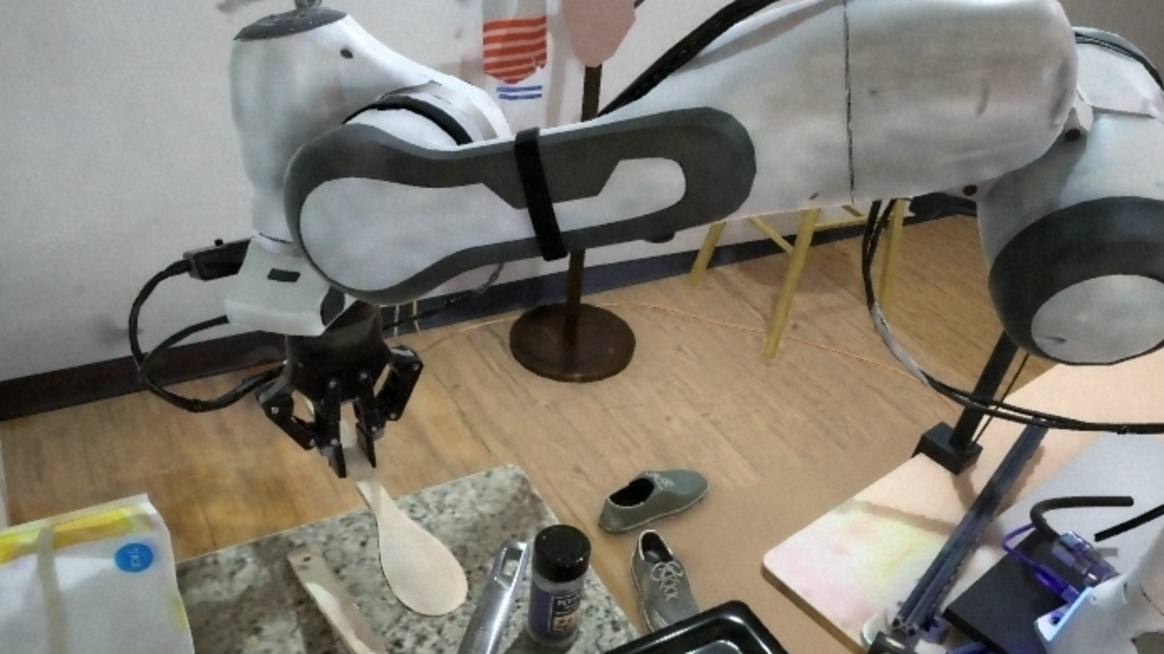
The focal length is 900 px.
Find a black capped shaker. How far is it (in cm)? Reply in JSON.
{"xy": [550, 607], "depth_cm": 71.7}
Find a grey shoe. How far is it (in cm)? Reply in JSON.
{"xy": [649, 493], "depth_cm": 207.0}
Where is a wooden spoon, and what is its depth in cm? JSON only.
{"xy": [411, 582], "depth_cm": 68.8}
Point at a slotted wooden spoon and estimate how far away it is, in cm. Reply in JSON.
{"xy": [327, 581], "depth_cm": 75.7}
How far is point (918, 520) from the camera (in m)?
1.09
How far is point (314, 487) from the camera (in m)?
2.07
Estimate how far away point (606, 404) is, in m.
2.41
